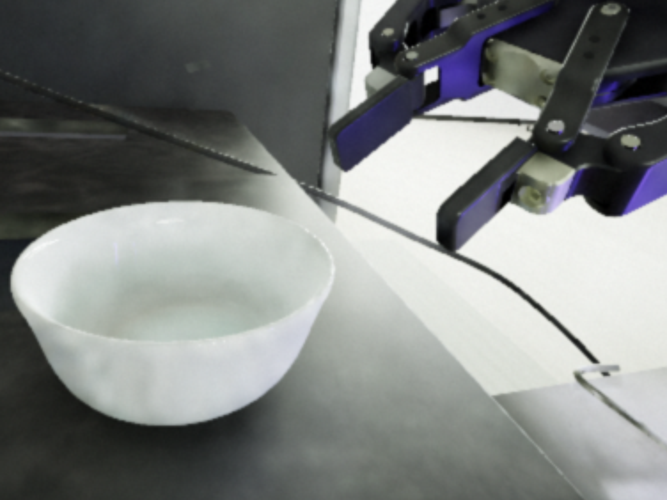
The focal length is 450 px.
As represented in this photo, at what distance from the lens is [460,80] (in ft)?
0.582

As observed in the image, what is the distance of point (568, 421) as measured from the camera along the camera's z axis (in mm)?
378

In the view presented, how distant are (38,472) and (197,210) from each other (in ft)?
0.406

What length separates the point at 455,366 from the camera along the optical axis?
22.3cm

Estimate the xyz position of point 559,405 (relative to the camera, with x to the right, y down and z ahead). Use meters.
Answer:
(0.176, 0.117, 0.393)

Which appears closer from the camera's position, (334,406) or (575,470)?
(334,406)

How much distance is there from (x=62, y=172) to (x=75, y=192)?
6.2 cm

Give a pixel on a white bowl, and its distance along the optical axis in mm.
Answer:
(121, 332), 199 mm

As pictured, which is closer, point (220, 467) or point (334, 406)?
point (220, 467)

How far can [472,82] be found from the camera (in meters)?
0.181

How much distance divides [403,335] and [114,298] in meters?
0.142

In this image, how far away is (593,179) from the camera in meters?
0.140

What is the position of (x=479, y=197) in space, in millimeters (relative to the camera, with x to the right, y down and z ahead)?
(42, -17, 133)

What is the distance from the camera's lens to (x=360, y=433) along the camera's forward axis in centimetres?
18.0

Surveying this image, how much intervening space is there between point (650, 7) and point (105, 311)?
252 mm

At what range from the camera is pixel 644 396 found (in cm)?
41.9

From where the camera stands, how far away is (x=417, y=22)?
0.608ft

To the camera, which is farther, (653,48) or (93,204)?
(93,204)
